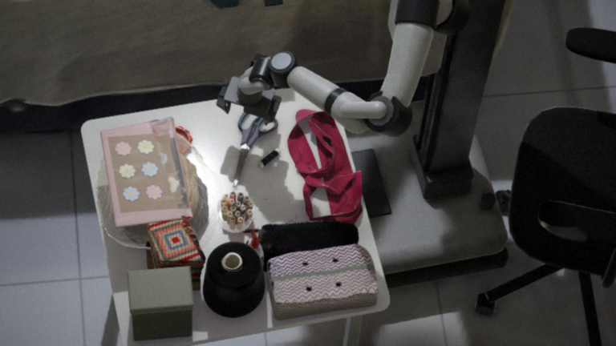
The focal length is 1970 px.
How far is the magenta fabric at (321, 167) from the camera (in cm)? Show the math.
True size ≈ 12.1 cm
Edges: (299, 174), (349, 160)
Apparent size = √((349 - 299)² + (174 - 160)²) = 52 px
Distance from the camera = focal length × true size / apparent size = 1970 × 12.1 / 52 = 458.4 cm
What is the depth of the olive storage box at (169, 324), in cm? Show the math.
True size ≈ 12.9 cm
Edges: (132, 328), (192, 322)
Apparent size = √((192 - 132)² + (328 - 322)²) = 60 px
Distance from the camera = focal length × true size / apparent size = 1970 × 12.9 / 60 = 423.6 cm
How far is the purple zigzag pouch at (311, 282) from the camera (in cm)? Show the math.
True size ≈ 23.8 cm
Edges: (268, 289), (376, 272)
Apparent size = √((376 - 268)² + (289 - 272)²) = 109 px
Distance from the camera = focal length × true size / apparent size = 1970 × 23.8 / 109 = 430.1 cm
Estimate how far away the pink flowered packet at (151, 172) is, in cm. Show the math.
True size ≈ 16.7 cm
Edges: (108, 181), (182, 166)
Apparent size = √((182 - 108)² + (181 - 166)²) = 76 px
Distance from the camera = focal length × true size / apparent size = 1970 × 16.7 / 76 = 432.9 cm
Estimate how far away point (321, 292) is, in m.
4.235
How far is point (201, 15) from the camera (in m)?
4.880
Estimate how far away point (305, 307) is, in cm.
426.9
